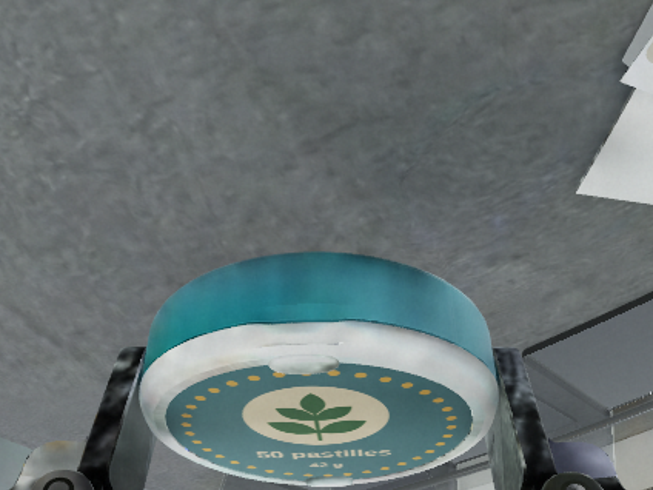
- How much distance separates the camera from the teal tin located at (287, 288)?
[a] 12.2cm
[b] 56.7cm
[c] 26.3cm
- a
- Let me know the depth of pixel (284, 230).
[a] 25.1cm
[b] 37.1cm
[c] 11.5cm
[d] 17.0cm
- a
- In this photo, does pixel (570, 479) lie less than 20cm from the point the shot was taken from?
[a] No
[b] Yes
- b
- Give me the depth of pixel (287, 14).
[a] 11.9cm
[b] 17.9cm
[c] 26.7cm
- b
